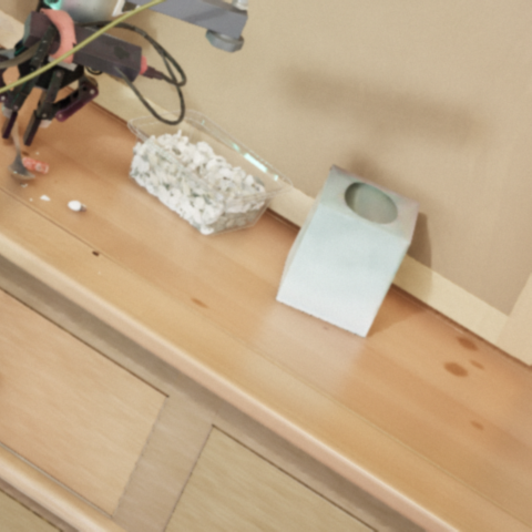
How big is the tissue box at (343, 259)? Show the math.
True size ≈ 17.4 cm
Endpoints: (316, 317), (380, 185)
Apparent size = √((380 − 316)² + (317 − 185)²) = 147 px
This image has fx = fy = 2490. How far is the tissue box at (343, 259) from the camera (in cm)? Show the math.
Distance = focal length × true size / apparent size = 2490 × 17.4 / 147 = 294.7 cm
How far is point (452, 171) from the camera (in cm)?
288.0
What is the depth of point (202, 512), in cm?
276.1
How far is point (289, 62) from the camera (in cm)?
294.2
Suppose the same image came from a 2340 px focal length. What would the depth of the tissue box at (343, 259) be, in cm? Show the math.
Distance = focal length × true size / apparent size = 2340 × 17.4 / 147 = 277.0 cm
